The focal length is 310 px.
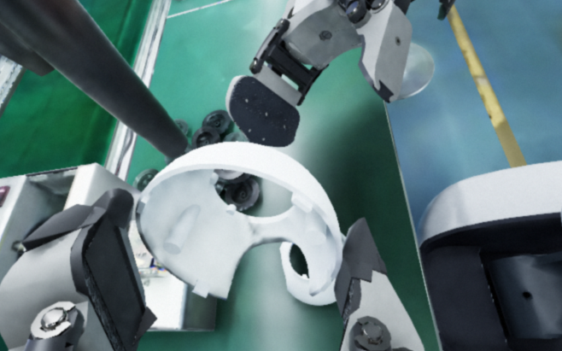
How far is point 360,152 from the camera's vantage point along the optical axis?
353 millimetres

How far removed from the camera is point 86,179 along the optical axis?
9.58 inches

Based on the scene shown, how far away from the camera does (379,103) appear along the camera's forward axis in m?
0.375

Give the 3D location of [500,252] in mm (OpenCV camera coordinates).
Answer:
(616, 216, 918)

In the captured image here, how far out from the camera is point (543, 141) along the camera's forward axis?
1163mm

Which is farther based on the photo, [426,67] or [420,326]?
[426,67]

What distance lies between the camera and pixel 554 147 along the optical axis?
1145 millimetres

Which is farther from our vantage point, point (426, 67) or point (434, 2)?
point (434, 2)

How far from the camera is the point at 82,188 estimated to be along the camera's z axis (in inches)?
9.48

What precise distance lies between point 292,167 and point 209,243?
0.226 ft

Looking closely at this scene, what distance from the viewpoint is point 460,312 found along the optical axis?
2.618 feet

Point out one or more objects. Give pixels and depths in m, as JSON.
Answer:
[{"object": "empty housing", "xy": [193, 229], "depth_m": 0.142}]

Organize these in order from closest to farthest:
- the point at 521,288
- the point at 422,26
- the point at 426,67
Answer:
the point at 521,288 < the point at 426,67 < the point at 422,26

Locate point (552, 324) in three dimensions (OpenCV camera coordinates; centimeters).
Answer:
(58.9, 32.3, 71.9)

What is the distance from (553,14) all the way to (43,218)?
6.335 feet

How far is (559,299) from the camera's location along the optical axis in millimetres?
727

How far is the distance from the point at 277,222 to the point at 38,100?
648 mm

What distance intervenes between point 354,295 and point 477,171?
50.34 inches
